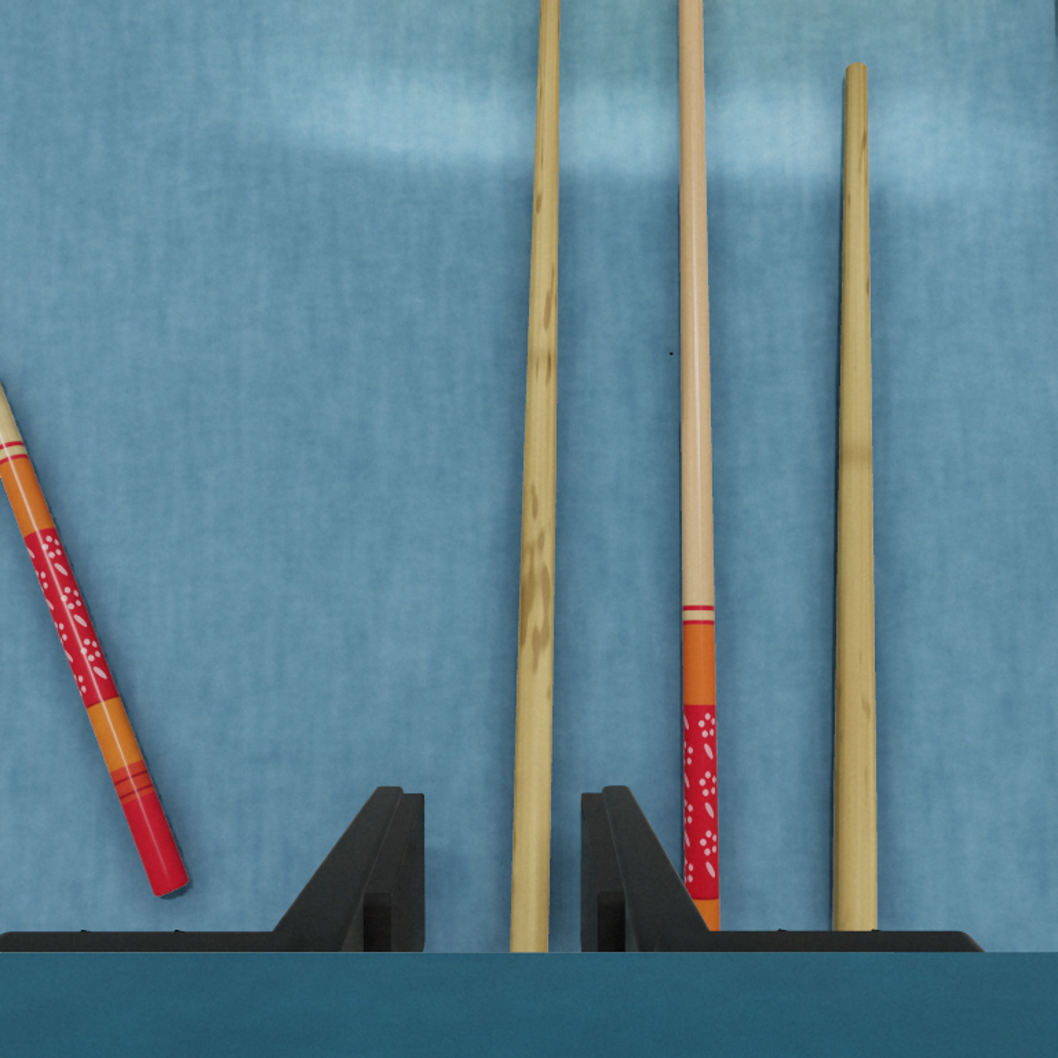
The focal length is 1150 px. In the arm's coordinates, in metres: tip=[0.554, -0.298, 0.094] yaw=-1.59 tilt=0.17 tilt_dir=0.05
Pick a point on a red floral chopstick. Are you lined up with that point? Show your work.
Red floral chopstick: pixel (98, 703)
Where the gripper would land: (510, 829)
Offset right in the image ≈ -0.072 m
Offset up in the image ≈ 0.023 m
Image right, in the arm's axes = (cos(yaw), sin(yaw)) = (cos(-1.59), sin(-1.59)) = (-0.019, -1.000)
Image up, in the arm's axes = (-sin(yaw), cos(yaw)) = (1.000, -0.019)
Move = offset right · image right + offset up · image up = -0.072 · (-0.019, -1.000) + 0.023 · (1.000, -0.019) = (0.024, 0.072) m
Target = tip + move = (0.554, -0.298) + (0.024, 0.072) = (0.578, -0.226) m
Length of the move = √(0.024² + 0.072²) = 0.076 m
Lined up (within 0.02 m)? 0.076 ≥ 0.02, so no
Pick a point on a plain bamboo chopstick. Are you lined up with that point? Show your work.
Plain bamboo chopstick: pixel (850, 564)
Where the gripper would land: (510, 829)
Offset right in the image ≈ 0.060 m
Offset up in the image ≈ 0.047 m
Image right, in the arm's axes = (cos(yaw), sin(yaw)) = (cos(-1.59), sin(-1.59)) = (-0.019, -1.000)
Image up, in the arm's axes = (-sin(yaw), cos(yaw)) = (1.000, -0.019)
Move = offset right · image right + offset up · image up = 0.060 · (-0.019, -1.000) + 0.047 · (1.000, -0.019) = (0.046, -0.061) m
Target = tip + move = (0.554, -0.298) + (0.046, -0.061) = (0.600, -0.359) m
Length of the move = √(0.046² + (-0.061)²) = 0.076 m
Lined up (within 0.02 m)? 0.076 ≥ 0.02, so no
